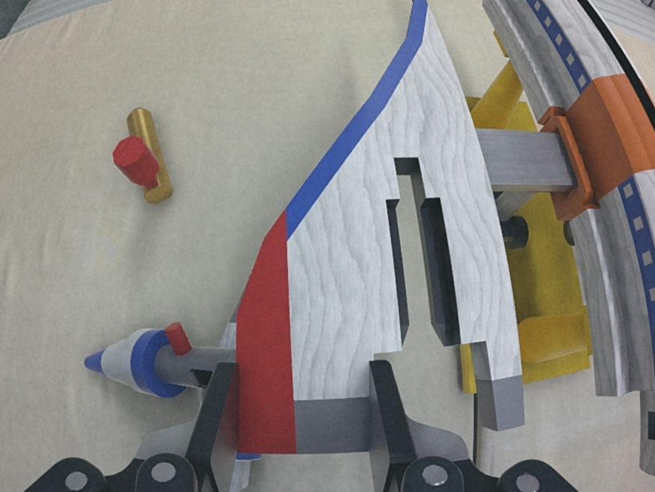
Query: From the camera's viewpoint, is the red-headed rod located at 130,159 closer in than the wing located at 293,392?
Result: No
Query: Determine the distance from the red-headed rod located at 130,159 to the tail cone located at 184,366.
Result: 0.116 m
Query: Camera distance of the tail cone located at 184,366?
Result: 0.153 m
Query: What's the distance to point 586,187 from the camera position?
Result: 0.115 m
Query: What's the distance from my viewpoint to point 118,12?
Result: 0.301 m
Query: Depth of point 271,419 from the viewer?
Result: 0.097 m
